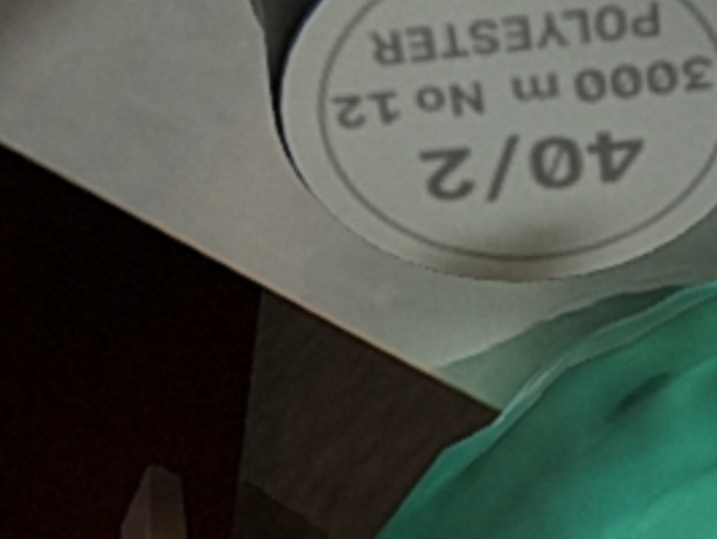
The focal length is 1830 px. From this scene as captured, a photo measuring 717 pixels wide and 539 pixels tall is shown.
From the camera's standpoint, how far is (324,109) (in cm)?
11.1

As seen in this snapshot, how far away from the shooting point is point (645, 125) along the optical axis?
0.111 m

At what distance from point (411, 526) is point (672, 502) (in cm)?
5.1

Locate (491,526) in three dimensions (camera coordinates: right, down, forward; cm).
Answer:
(2.0, 3.9, 27.9)

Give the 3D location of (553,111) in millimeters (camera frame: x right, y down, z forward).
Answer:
(12, -10, 111)

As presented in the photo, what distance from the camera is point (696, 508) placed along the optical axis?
25.9 cm

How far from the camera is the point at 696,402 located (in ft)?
0.859

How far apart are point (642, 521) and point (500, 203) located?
0.516 feet

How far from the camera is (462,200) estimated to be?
116 millimetres

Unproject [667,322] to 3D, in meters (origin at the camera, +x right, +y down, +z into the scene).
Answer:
(0.047, 0.008, 0.276)

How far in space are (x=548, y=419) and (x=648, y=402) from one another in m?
0.017

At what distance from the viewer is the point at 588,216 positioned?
0.117 metres

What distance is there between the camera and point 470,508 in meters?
0.284

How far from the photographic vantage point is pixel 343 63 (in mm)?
109

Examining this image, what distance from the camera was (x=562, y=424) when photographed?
27.8 cm
